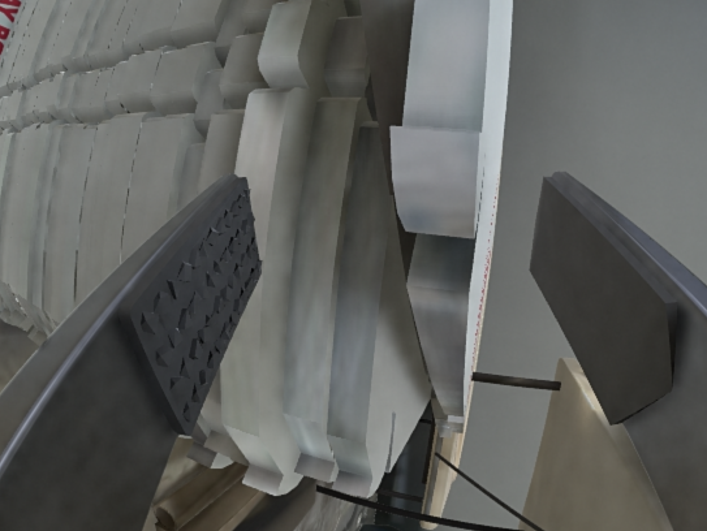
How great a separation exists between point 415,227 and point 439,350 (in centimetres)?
7.0

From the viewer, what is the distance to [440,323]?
0.12 m

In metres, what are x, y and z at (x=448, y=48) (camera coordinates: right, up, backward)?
(0.018, 0.044, -0.073)

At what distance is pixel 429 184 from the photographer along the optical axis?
0.245 ft

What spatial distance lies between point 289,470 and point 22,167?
0.888 feet

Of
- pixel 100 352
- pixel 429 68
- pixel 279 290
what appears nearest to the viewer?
pixel 100 352

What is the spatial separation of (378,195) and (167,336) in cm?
9.7

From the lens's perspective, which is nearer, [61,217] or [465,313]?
[465,313]

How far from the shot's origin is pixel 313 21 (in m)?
0.12

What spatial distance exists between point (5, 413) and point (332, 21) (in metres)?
0.15

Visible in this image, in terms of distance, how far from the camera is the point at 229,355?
5.20 inches

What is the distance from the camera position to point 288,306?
0.471 feet

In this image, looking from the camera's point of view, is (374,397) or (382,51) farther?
(374,397)

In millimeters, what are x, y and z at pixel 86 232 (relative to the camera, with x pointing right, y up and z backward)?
(-145, 15, -189)

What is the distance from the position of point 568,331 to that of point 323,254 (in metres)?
0.09

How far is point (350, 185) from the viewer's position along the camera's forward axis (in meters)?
0.14

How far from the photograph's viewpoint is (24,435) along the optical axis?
0.091 ft

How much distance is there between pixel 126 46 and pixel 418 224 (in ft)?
0.69

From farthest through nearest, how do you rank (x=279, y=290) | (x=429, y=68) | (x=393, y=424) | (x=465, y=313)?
(x=393, y=424) → (x=279, y=290) → (x=465, y=313) → (x=429, y=68)

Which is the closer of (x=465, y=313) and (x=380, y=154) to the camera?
(x=465, y=313)

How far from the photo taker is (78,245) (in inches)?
7.59

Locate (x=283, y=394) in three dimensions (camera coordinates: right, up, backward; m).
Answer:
(-0.027, -0.048, -0.147)

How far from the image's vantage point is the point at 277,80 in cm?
13.1
